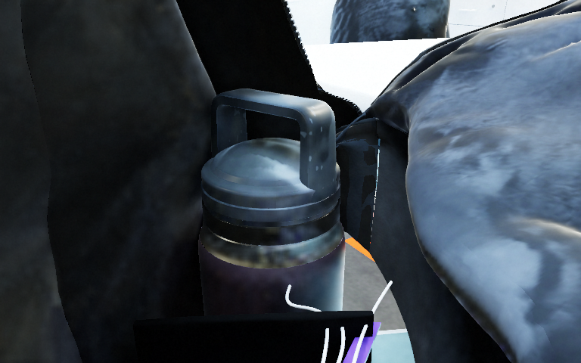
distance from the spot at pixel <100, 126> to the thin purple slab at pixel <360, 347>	13.9 centimeters
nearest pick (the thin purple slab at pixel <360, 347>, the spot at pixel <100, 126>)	The spot at pixel <100, 126>
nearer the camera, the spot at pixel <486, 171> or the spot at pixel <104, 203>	The spot at pixel <486, 171>
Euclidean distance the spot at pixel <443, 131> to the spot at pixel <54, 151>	13.7 centimeters
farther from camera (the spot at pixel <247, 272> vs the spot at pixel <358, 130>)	The spot at pixel <358, 130>
